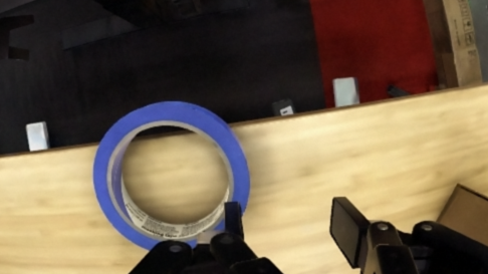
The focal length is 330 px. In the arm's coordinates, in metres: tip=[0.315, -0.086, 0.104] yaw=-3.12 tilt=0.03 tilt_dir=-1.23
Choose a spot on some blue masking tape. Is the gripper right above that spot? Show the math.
Blue masking tape: pixel (136, 225)
Going straight down, the gripper lands at: (269, 179)
Offset right in the picture ≈ -0.091 m
Offset up in the picture ≈ -0.026 m
Picture right, in the arm's axes = (cos(yaw), sin(yaw)) = (cos(-3.12), sin(-3.12)) = (-1.000, -0.022)
Picture up, in the arm's axes = (-sin(yaw), cos(yaw)) = (0.022, -1.000)
Move = offset right × picture right + offset up × picture up = -0.091 × (-1.000, -0.022) + (-0.026) × (0.022, -1.000) = (0.090, 0.028) m
New position = tip + move = (0.315, -0.086) + (0.090, 0.028) = (0.405, -0.058) m
Distance to move = √(0.090² + 0.028²) = 0.094 m
Lined up (within 0.02 m)? 0.094 ≥ 0.02, so no
